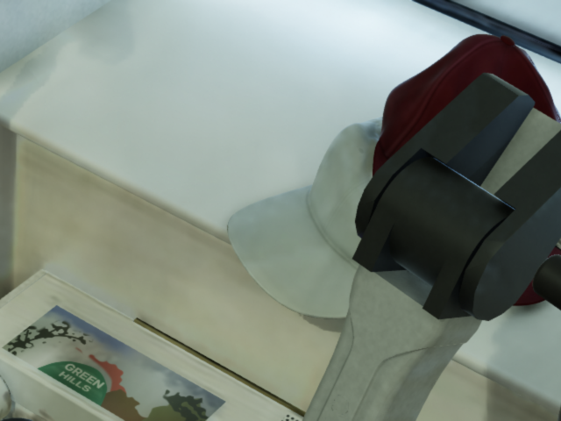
Q1. hey which is further back, pixel (117, 140) or pixel (551, 159)
1. pixel (117, 140) 2. pixel (551, 159)
A1. 1

Q2. Camera-to-pixel (280, 308) range?
1. 0.99 m 2. 1.50 m
A2. 2

Q3. Kindly provide the distance between pixel (280, 308) and pixel (551, 159).
1. 0.28 m 2. 0.14 m 3. 0.07 m 4. 0.59 m
A3. 4

